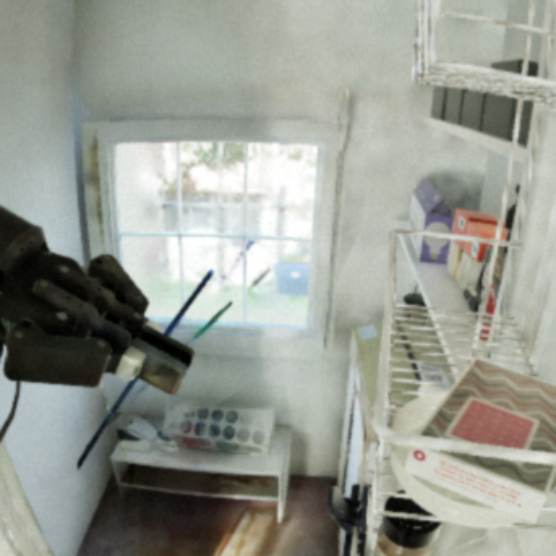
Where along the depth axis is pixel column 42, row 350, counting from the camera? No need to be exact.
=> About 24 centimetres
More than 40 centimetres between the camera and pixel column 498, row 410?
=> No
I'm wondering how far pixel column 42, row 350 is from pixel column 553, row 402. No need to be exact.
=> About 27 centimetres
